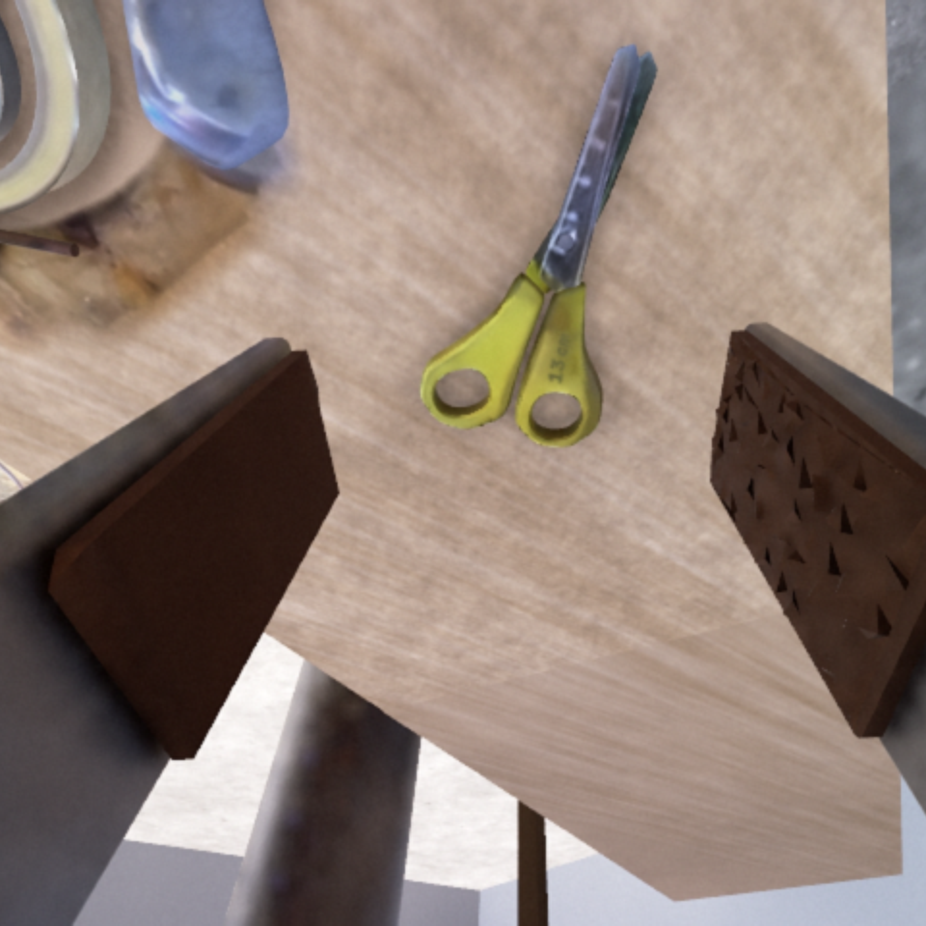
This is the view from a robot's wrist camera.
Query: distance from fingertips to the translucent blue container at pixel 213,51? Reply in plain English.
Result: The Euclidean distance from the gripper fingertips to the translucent blue container at pixel 213,51 is 13.1 cm.
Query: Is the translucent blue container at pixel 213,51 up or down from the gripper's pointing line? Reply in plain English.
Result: In gripper coordinates, pointing straight at the translucent blue container at pixel 213,51 requires the gripper to move up.
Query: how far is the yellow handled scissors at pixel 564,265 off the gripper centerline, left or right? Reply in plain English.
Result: The side offset from the fingertips to the yellow handled scissors at pixel 564,265 works out to 1.3 cm right.
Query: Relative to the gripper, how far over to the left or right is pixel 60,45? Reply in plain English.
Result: The left/right gap between the gripper fingers and pixel 60,45 measures 10.4 cm left.
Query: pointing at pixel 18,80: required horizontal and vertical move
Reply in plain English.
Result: The gripper is lined up with pixel 18,80 once it moves 12.7 cm left and 5.3 cm up.
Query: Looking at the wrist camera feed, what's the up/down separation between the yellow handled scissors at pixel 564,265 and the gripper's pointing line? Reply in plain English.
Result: In the wrist camera image, the vertical offset of the yellow handled scissors at pixel 564,265 from the gripper's pointing line is 0.6 cm up.
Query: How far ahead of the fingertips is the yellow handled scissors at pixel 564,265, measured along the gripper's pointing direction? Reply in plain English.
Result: Along where the gripper points, the separation between its tips and the yellow handled scissors at pixel 564,265 is 10.3 cm.
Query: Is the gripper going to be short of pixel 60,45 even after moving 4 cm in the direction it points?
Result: Yes.
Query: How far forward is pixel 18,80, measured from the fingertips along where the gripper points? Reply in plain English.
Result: Along the gripper's pointing direction, pixel 18,80 lies ahead of the fingertips by 9.5 cm.
